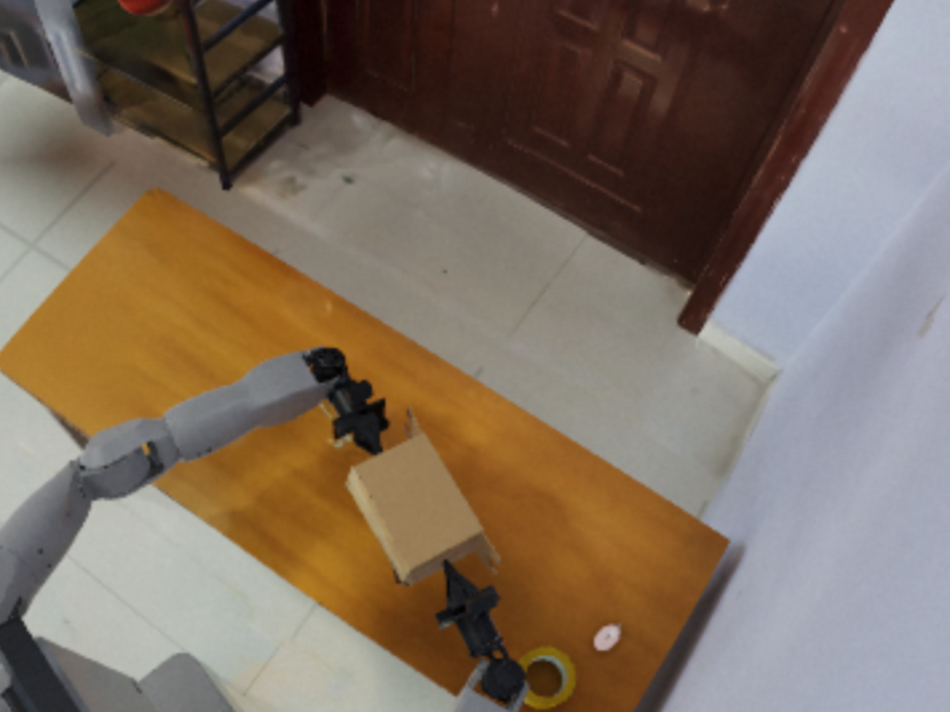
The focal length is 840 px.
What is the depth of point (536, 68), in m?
2.333
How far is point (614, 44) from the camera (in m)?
2.101
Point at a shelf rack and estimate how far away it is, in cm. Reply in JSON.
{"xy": [156, 81], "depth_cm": 234.8}
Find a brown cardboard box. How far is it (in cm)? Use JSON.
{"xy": [405, 483], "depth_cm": 140.0}
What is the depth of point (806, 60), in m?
1.802
